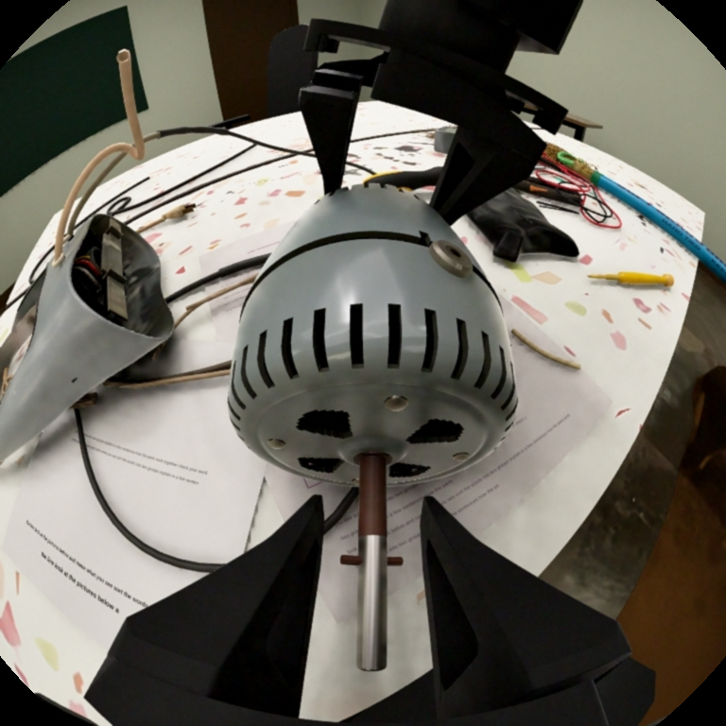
Can you tell how far the grey fan stand seen at (72, 321) is from the camera in inches? Digits only.
4.9

Can you tell how far the small yellow screwdriver seen at (646, 280) is from the camera in inches? Digits only.
8.7

Can you tell how far the point at (106, 247) is from the camera in inches? Digits only.
7.3

